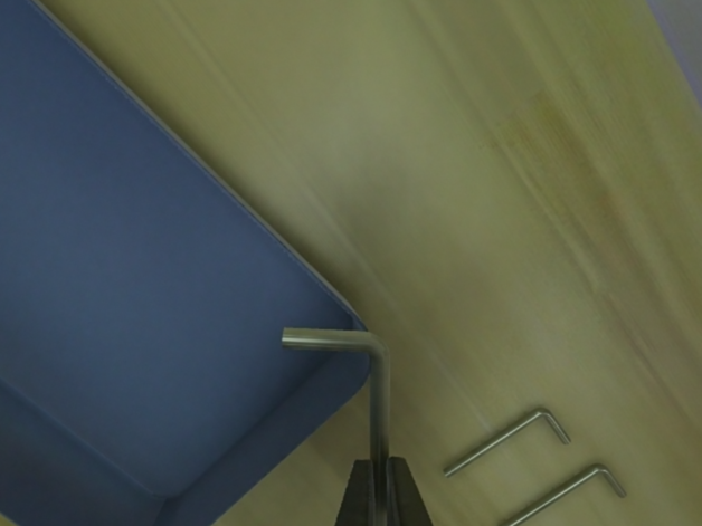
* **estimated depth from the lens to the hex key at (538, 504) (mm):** 200
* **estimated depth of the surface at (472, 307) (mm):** 182
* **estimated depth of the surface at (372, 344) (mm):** 82
